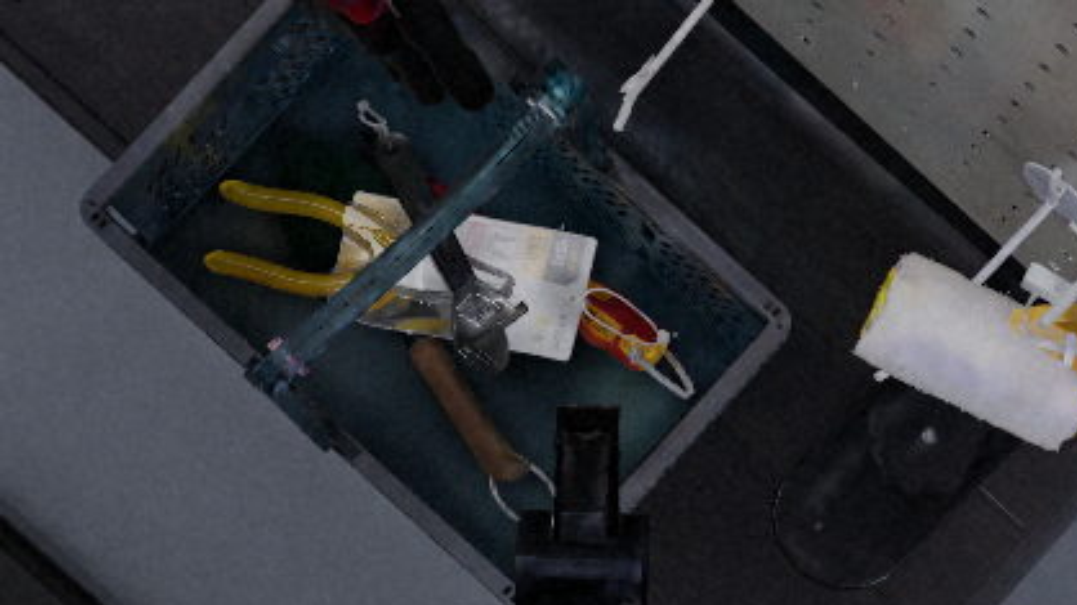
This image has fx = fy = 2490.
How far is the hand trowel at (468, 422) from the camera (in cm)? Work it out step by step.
True size: about 10.4 cm
Edges: (397, 331), (513, 478)
Size in pixels = sqrt((513 - 397)^2 + (478 - 331)^2) = 187 px
Depth = focal length * true size / size in pixels = 2490 * 10.4 / 187 = 138.5 cm
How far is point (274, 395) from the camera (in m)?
1.106
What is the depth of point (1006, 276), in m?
1.376
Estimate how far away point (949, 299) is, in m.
0.853
